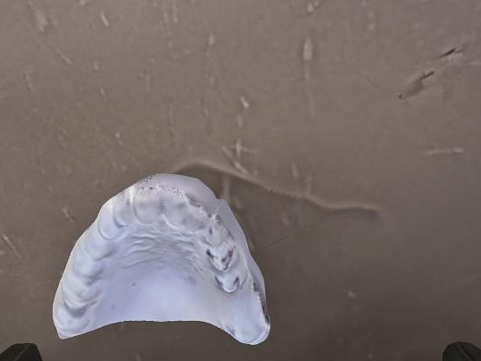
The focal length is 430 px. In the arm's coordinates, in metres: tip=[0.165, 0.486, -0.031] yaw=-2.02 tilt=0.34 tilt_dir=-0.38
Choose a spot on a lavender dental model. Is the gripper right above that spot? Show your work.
Lavender dental model: at (166, 247)
Spot straight below the gripper: (244, 284)
Error right in the picture ≈ -0.026 m
Error up in the picture ≈ 0.008 m
Picture right, in the arm's axes = (cos(yaw), sin(yaw)) = (cos(-2.02), sin(-2.02)) = (-0.434, -0.901)
Picture up, in the arm's axes = (-sin(yaw), cos(yaw)) = (0.901, -0.434)
Move = error right × picture right + error up × picture up = -0.026 × (-0.434, -0.901) + 0.008 × (0.901, -0.434) = (0.018, 0.020) m
Target = tip + move = (0.165, 0.486) + (0.018, 0.020) = (0.183, 0.506) m
Distance to move = √(0.018² + 0.020²) = 0.027 m
Lined up (within 0.02 m)? 0.027 ≥ 0.02, so no
